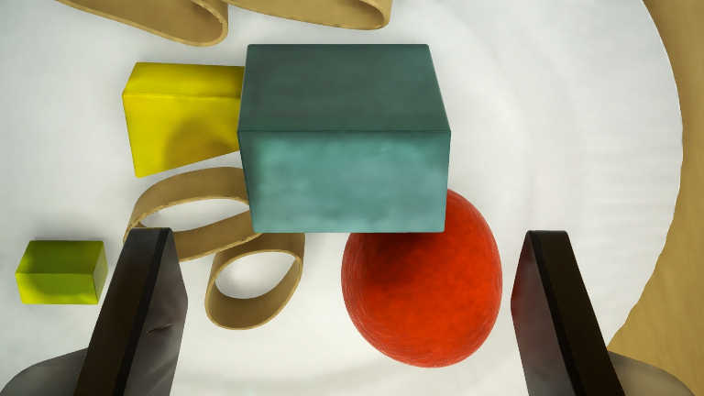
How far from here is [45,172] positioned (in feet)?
0.62

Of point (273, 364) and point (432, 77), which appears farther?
point (273, 364)

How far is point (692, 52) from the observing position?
6.50 inches

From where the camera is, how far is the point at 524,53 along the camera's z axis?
0.16 m

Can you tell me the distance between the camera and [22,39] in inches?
6.36

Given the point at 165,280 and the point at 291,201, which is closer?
the point at 165,280

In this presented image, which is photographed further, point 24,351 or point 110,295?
point 24,351

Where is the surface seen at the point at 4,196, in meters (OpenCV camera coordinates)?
(-0.095, 0.000, 0.194)

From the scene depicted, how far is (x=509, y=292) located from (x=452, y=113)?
6.5 centimetres

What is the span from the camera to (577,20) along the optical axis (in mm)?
146

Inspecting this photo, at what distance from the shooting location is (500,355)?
21.9cm

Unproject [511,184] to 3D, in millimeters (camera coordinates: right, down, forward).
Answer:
(43, -4, 190)

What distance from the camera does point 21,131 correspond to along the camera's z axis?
179 millimetres

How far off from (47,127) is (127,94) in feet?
0.12

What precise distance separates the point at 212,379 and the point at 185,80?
5.02 inches

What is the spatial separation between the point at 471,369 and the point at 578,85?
106mm

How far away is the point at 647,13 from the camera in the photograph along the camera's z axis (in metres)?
0.14
